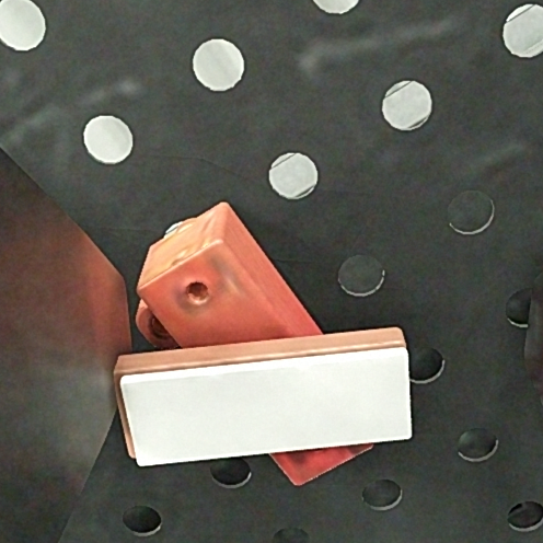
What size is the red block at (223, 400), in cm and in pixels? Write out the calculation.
Real size ≈ 3.2 cm
Edge pixels: (119, 411), (409, 382)
Apparent size = √((409 - 119)² + (411 - 382)²) = 291 px
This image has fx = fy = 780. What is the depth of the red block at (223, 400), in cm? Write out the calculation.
Distance = focal length × real size / apparent size = 780 × 3.2 / 291 = 8.6 cm
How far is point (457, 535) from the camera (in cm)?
11.9
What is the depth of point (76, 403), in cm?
7.3
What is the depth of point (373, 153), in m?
0.094
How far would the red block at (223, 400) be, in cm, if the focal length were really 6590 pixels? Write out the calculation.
Distance = focal length × real size / apparent size = 6590 × 3.2 / 291 = 72.5 cm
